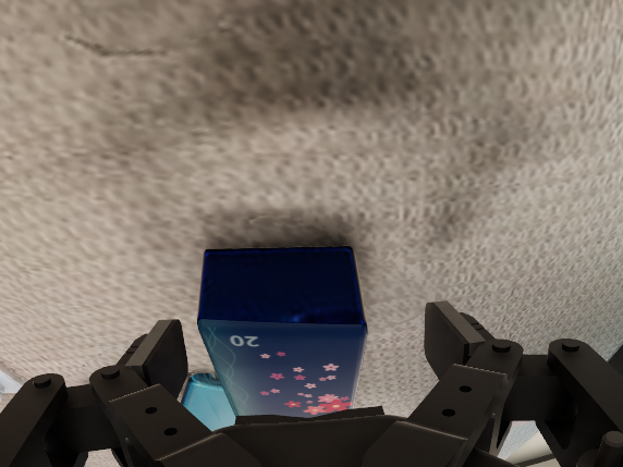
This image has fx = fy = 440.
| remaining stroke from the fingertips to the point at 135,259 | 1 centimetre. |
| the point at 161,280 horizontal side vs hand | Left. |
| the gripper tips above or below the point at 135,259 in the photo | Below. |
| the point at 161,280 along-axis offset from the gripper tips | 2 centimetres. |
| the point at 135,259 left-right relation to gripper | Left. |
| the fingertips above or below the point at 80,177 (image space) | Below. |
